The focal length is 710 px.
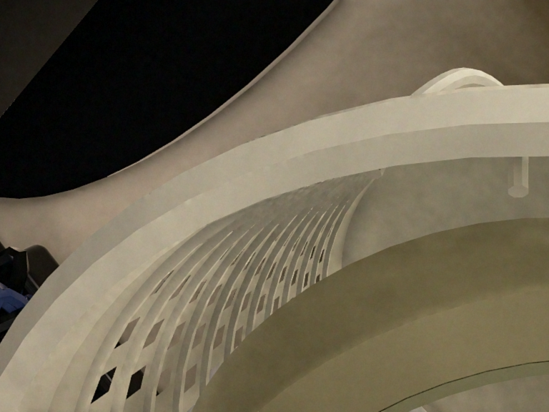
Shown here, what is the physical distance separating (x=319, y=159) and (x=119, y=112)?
0.568 feet

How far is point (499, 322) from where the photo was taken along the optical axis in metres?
0.07

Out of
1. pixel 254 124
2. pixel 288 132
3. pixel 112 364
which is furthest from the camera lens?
pixel 254 124

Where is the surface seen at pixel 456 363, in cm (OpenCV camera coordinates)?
(1.9, 1.7, 7.7)

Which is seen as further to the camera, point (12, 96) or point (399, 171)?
point (399, 171)

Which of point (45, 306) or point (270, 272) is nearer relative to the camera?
point (45, 306)

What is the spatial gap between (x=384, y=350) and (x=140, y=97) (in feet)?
0.53

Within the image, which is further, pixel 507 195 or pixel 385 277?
pixel 507 195

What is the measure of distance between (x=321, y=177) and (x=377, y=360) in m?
0.02

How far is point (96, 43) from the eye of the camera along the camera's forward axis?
0.22 m

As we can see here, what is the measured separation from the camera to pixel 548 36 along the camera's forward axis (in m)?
0.20

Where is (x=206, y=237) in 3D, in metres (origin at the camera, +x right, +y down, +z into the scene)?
(-0.008, 0.004, 0.088)

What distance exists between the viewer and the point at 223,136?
23.2 centimetres

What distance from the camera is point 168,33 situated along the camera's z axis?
212 millimetres

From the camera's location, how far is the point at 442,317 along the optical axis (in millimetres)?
75

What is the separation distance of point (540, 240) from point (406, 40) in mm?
137

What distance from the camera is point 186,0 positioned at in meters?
0.21

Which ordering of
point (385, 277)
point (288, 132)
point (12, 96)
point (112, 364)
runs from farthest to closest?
point (12, 96), point (112, 364), point (385, 277), point (288, 132)

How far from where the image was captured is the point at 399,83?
21.2 cm

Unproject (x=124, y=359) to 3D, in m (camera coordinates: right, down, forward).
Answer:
(-0.023, 0.023, 0.108)

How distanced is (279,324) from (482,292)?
2.6 cm

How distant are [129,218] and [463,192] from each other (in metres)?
0.16

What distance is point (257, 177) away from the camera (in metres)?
0.06
